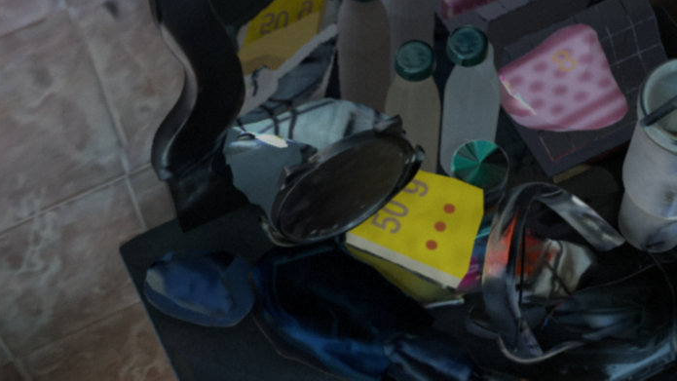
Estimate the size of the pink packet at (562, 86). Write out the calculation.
Real size ~ 12.6 cm
Opposite edges: (506, 111), (609, 66)
Size in the image = sqrt((609 - 506)**2 + (111 - 66)**2) = 112 px
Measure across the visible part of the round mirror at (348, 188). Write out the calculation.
Real size ~ 17.9 cm
Opposite edges: (264, 230), (423, 151)
Size in the image = sqrt((423 - 264)**2 + (230 - 151)**2) = 178 px
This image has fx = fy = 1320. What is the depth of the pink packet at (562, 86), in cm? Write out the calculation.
Distance = focal length * real size / size in the image = 1320 * 12.6 / 112 = 148.5 cm
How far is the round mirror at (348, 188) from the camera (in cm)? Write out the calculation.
Distance = focal length * real size / size in the image = 1320 * 17.9 / 178 = 132.7 cm
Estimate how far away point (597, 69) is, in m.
1.48
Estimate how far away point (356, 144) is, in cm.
124.9
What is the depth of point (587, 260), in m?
1.44
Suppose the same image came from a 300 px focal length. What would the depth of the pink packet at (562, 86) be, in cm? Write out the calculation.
Distance = focal length * real size / size in the image = 300 * 12.6 / 112 = 33.8 cm
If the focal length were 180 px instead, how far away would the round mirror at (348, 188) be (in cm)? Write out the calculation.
Distance = focal length * real size / size in the image = 180 * 17.9 / 178 = 18.1 cm
